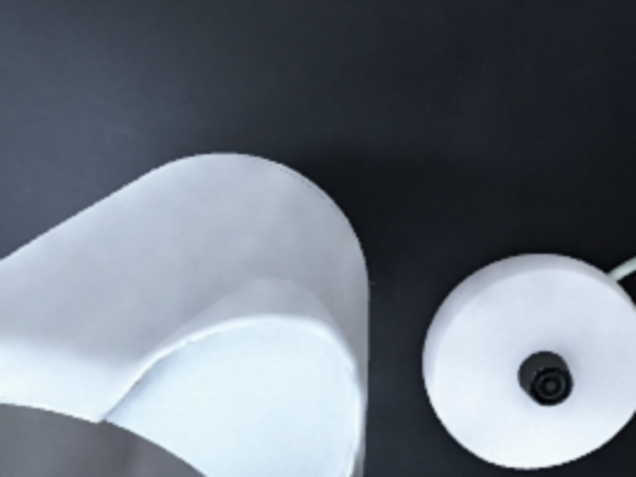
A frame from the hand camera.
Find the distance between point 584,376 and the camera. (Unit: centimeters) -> 28.6 cm
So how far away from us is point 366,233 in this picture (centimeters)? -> 28.4 cm
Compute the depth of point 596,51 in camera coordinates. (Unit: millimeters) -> 242 mm
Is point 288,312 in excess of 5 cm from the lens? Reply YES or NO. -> YES
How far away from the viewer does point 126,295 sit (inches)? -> 4.0 in
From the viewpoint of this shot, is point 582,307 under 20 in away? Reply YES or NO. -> YES
